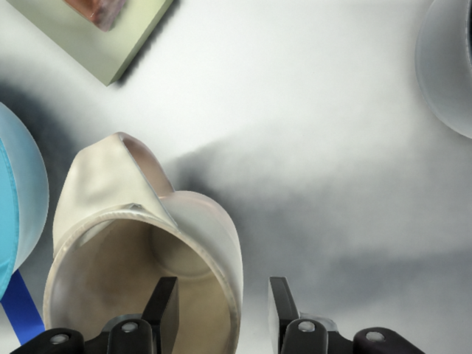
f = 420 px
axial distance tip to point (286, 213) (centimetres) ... 8.2
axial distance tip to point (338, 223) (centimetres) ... 7.7
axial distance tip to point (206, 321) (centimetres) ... 3.7
